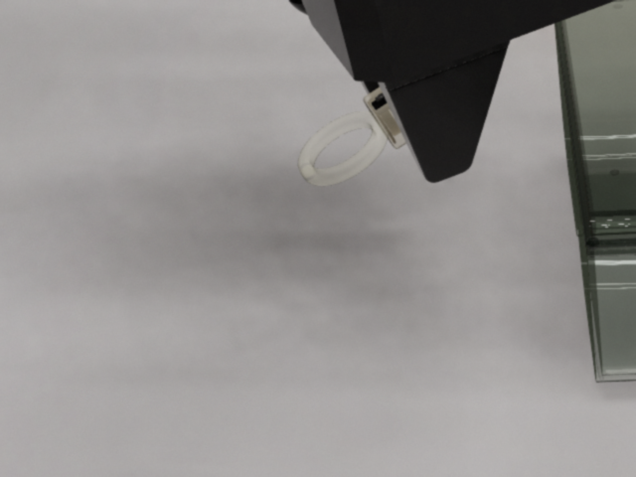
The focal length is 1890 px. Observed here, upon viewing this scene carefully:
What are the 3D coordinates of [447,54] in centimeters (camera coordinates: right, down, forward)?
(2.2, -3.2, 32.4)

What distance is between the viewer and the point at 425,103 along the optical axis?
1.353 feet

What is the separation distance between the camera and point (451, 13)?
1.052 feet

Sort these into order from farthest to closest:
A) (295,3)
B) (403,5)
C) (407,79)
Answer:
(407,79)
(295,3)
(403,5)

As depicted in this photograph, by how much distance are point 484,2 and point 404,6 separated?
1.4cm

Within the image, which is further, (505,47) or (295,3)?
(505,47)

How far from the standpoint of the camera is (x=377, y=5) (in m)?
0.32

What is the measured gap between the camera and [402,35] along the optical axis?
32.0 cm

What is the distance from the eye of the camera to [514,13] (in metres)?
0.32

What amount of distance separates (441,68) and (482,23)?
0.272 ft

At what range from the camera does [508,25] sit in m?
0.33

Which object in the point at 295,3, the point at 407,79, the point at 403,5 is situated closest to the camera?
the point at 403,5

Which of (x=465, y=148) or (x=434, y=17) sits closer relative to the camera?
(x=434, y=17)

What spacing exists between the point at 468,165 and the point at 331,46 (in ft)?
0.33

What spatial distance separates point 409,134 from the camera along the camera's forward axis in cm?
41.7

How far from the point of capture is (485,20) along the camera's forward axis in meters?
0.32

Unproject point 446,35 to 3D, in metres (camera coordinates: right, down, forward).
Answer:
(0.022, -0.035, 0.322)

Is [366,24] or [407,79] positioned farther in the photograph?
[407,79]

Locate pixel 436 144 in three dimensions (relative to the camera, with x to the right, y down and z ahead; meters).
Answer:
(0.027, -0.021, 0.423)

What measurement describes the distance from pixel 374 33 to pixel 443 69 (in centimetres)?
8.9

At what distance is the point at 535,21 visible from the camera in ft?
1.07
